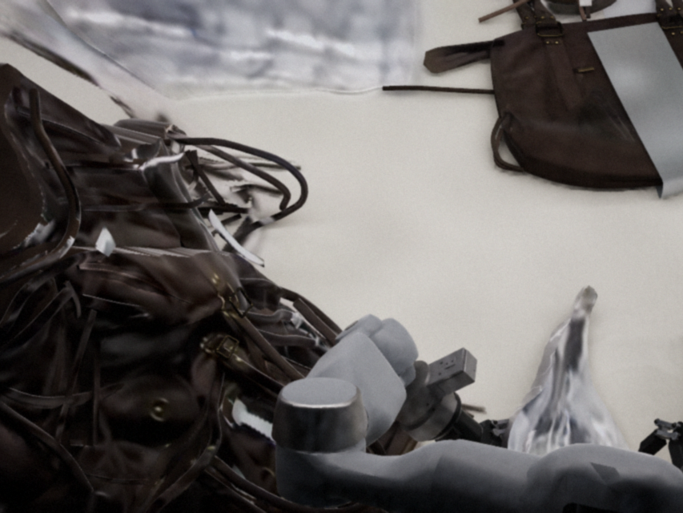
The camera sees the brown handbag at (673, 87) at a depth of 3.06 m.
Ranking the spot at (362, 82) and the spot at (270, 482) by depth, the farther comes out as the spot at (362, 82).
Measured point to point, the brown handbag at (673, 87) and the spot at (186, 269) are 0.96 m apart.
A straight line from the spot at (267, 310) to the spot at (270, 482) would be 0.28 m long.
Between the spot at (186, 269) and the spot at (265, 43), the one more in the foreground is the spot at (186, 269).
The straight-line distance between the spot at (283, 372) and the spot at (346, 51) is 0.78 m.
